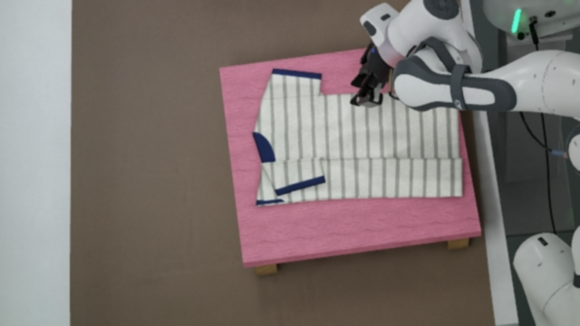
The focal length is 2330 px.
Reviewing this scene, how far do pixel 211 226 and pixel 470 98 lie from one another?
695 millimetres

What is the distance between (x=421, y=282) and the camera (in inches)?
173.75

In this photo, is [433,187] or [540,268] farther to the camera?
[433,187]

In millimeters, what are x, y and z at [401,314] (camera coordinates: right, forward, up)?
(211, 4383, -286)

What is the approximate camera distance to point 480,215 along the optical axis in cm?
447.8

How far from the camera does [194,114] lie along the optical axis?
15.194ft

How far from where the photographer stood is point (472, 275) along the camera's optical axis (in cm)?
441.4

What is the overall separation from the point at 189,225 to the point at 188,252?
0.059 metres

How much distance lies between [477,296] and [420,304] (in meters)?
0.109

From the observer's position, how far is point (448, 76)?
406.3 cm

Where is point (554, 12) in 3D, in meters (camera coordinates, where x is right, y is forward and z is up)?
(0.540, 4.761, 0.308)

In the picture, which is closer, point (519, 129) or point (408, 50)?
point (408, 50)

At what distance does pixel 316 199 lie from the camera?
4403mm

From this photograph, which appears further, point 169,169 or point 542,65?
point 169,169

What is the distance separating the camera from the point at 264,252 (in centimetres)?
435.8

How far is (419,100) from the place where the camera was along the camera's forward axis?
411.0 cm

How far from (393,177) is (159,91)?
551 mm
